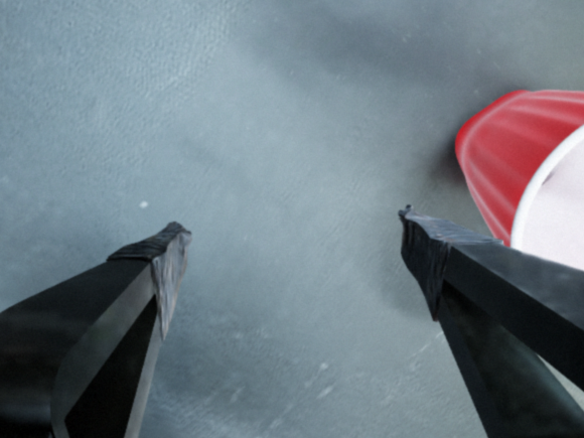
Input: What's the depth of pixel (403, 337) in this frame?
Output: about 351 mm
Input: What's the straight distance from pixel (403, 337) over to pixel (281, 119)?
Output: about 167 mm
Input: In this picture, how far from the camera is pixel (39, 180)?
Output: about 290 mm
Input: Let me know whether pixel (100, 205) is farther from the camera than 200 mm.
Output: yes
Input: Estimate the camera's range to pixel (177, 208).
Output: about 303 mm
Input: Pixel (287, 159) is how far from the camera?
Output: about 296 mm
